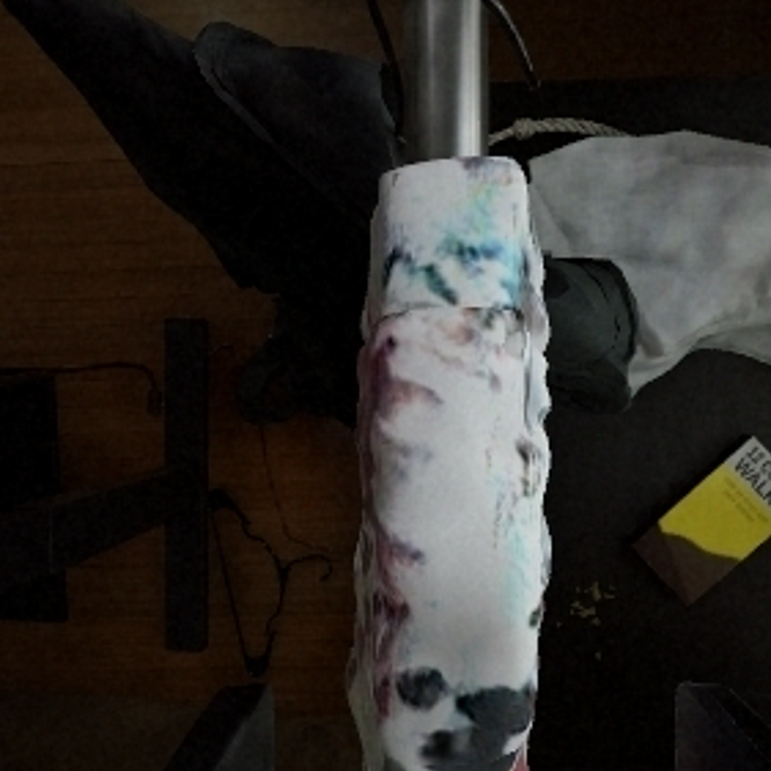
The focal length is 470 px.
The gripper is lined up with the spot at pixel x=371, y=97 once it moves 28 mm left and 161 mm up.
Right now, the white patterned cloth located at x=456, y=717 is 37 mm from the gripper tips.
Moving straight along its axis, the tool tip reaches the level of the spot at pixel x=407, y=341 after 30 mm.
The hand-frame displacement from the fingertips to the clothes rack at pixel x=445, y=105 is 3 mm left, 117 mm up and 33 mm forward.
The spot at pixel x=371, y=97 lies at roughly 172 mm from the camera.
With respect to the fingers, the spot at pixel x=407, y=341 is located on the left.
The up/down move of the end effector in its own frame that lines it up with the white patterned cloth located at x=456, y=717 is 21 mm down.
